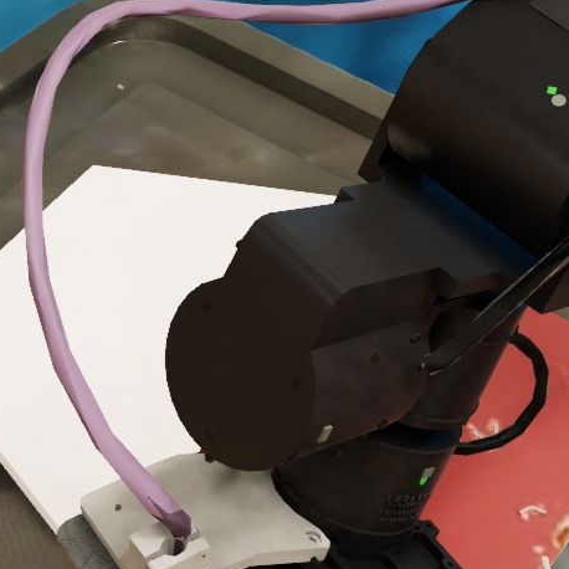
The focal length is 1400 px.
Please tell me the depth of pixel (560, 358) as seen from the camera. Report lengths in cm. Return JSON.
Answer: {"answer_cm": 67.7}
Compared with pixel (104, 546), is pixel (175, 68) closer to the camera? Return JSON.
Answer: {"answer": false}
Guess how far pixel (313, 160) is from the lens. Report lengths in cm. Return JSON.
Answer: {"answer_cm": 78.3}
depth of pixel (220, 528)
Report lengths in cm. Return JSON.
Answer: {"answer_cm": 46.5}
